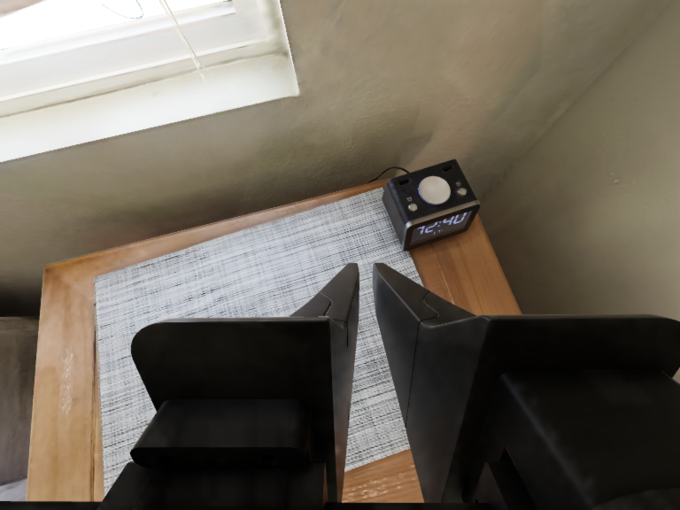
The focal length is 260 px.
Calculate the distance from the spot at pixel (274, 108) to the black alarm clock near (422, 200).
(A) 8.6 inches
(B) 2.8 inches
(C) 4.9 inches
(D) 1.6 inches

(A) 8.6 inches

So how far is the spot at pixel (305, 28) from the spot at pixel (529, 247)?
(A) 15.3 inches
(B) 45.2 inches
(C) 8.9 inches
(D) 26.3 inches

(D) 26.3 inches

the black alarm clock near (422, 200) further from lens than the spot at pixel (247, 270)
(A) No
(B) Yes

(A) No

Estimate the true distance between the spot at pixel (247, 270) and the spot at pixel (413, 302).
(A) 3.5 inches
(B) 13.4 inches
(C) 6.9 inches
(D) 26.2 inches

(B) 13.4 inches

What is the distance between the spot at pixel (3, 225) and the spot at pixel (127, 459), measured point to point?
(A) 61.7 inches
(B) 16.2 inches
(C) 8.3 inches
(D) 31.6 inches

(B) 16.2 inches

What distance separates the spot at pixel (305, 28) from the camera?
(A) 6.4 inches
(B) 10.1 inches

(B) 10.1 inches

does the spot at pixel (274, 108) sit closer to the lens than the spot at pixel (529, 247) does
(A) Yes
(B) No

(A) Yes

